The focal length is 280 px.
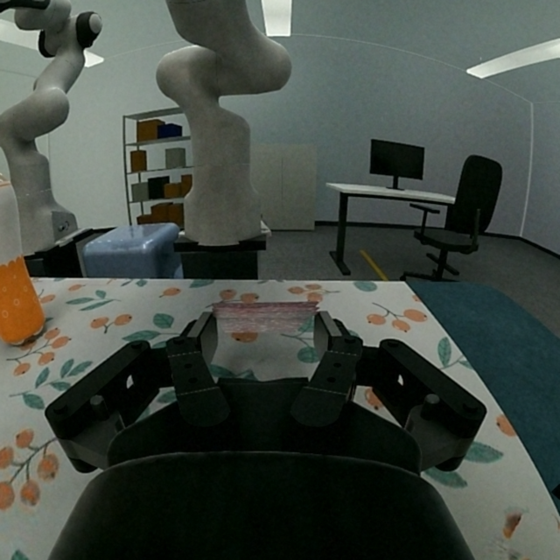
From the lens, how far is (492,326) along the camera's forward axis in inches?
9.70

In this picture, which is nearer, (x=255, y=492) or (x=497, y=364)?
(x=255, y=492)

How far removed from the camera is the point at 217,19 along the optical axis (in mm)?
242

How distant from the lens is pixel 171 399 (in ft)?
0.555

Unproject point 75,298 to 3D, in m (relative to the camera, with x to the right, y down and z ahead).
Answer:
(-0.274, 0.025, 0.297)

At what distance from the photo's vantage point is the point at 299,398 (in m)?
0.065

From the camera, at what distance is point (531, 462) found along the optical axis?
95 millimetres

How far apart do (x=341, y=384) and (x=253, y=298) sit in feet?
0.794

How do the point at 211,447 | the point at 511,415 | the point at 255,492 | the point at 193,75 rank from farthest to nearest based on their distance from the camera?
the point at 193,75 > the point at 511,415 > the point at 211,447 > the point at 255,492

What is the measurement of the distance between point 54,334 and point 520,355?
1.589ft

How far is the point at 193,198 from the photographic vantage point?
1.531ft

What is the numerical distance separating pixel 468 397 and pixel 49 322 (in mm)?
374

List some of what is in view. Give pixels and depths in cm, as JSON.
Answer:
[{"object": "thin rectangular slab", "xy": [249, 324], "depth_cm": 18.1}]

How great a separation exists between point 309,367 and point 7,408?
0.839ft

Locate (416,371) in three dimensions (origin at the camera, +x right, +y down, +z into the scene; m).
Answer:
(0.049, 0.033, 0.086)

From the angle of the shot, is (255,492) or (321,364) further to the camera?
(321,364)

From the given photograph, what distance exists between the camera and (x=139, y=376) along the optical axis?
10.1 centimetres

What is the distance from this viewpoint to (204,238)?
1.539 feet
